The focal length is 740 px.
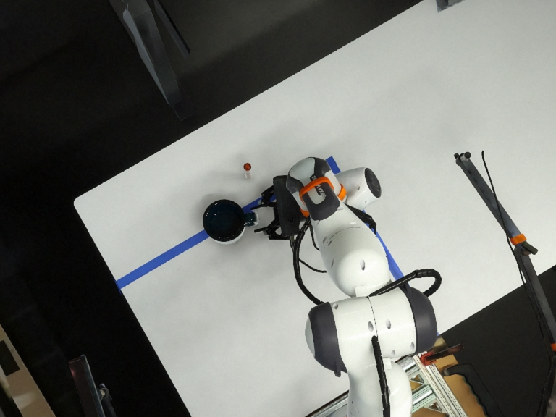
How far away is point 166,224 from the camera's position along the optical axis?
6.179ft

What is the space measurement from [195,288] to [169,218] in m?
0.189

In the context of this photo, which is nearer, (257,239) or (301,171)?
(301,171)

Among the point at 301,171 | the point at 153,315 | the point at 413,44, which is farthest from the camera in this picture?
the point at 413,44

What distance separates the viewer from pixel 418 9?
1.990 metres

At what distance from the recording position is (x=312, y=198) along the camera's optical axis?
1.428 metres

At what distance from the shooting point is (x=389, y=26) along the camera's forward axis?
198.1cm

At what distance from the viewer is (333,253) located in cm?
128.6

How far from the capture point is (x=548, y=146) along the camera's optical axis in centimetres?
193.1

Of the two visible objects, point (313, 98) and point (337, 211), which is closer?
point (337, 211)

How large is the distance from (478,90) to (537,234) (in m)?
0.396

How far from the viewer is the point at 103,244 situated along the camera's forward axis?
187.3 cm

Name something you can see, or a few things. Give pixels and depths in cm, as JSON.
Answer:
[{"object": "dark teal mug", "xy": [231, 224], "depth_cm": 187.2}]

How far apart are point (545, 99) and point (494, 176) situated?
0.246m

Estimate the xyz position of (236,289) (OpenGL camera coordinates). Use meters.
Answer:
(-0.104, -0.204, -1.858)

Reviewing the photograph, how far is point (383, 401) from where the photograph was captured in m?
1.165

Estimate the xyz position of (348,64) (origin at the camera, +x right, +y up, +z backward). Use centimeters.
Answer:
(18.5, 37.7, -196.2)

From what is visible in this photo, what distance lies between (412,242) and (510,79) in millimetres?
501
